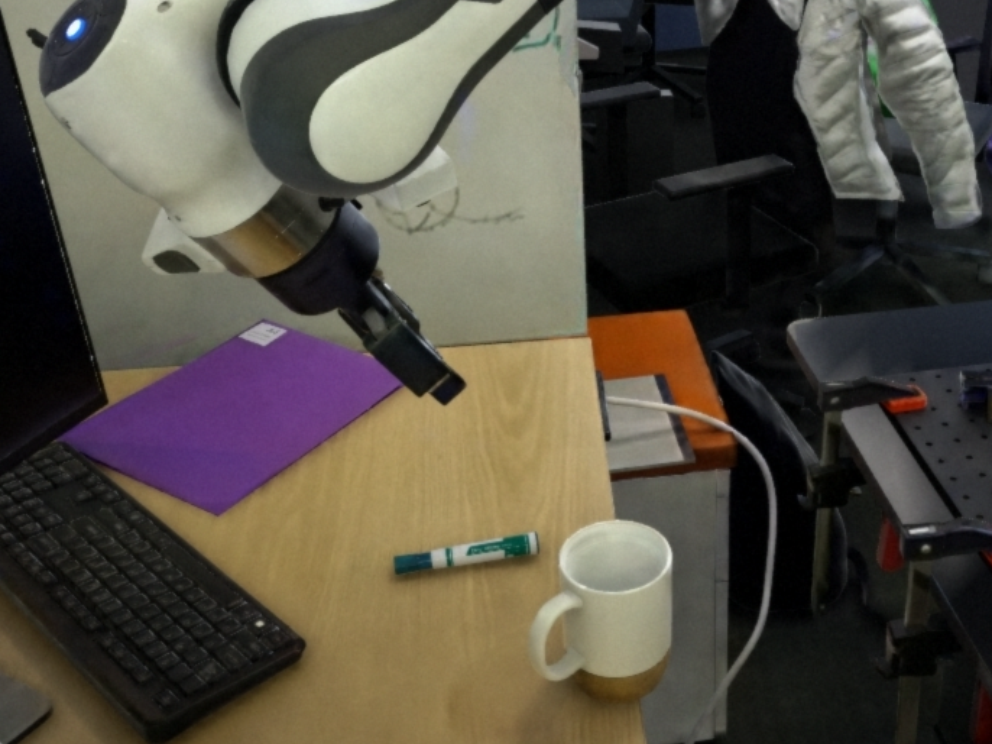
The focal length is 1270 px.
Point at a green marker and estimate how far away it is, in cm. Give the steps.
Location: (479, 549)
Edges: (430, 558), (539, 542)
Size in the image = √((539 - 430)² + (558 - 542)²) = 110 px
True size ≈ 9.7 cm
Depth = focal length · true size / size in the image = 1270 · 9.7 / 110 = 112.0 cm
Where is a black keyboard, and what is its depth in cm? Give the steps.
Location: (138, 614)
Edges: (56, 649), (177, 532)
Size in the image = √((177 - 56)² + (649 - 532)²) = 168 px
True size ≈ 14.9 cm
Depth = focal length · true size / size in the image = 1270 · 14.9 / 168 = 112.6 cm
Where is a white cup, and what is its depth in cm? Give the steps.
Location: (609, 623)
Edges: (582, 690), (645, 525)
Size in the image = √((645 - 582)² + (690 - 525)²) = 177 px
True size ≈ 13.5 cm
Depth = focal length · true size / size in the image = 1270 · 13.5 / 177 = 96.9 cm
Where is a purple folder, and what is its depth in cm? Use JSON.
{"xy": [161, 440], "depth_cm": 133.0}
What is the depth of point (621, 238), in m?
2.567
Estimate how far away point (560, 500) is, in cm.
124.3
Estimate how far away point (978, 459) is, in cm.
106.5
